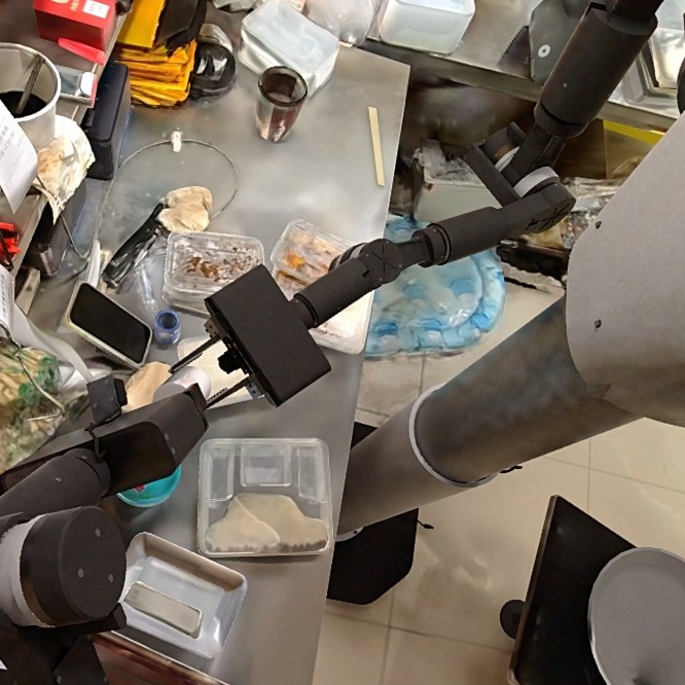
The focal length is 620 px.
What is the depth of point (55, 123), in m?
0.758
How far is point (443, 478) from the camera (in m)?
0.988
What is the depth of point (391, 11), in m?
1.305
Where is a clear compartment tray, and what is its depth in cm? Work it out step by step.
Pixel: (235, 475)
Edge pixels: (198, 497), (330, 497)
Span in pixels = 330 − 198 = 132 px
Physical span ≈ 20.4 cm
Distance from the camera = focal length × physical span / span in pixels = 620 × 20.4 / 132 = 95.8 cm
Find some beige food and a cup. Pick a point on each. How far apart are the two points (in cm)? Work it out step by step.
Beige food: at (243, 514), depth ≈ 92.9 cm
Cup: at (272, 117), depth ≈ 113.4 cm
Offset across the image ≈ 68.4 cm
Depth offset = 113.4 − 92.9 = 20.5 cm
Straight-line distance = √(offset across the image² + depth offset²) = √(68.4² + 20.5²) = 71.4 cm
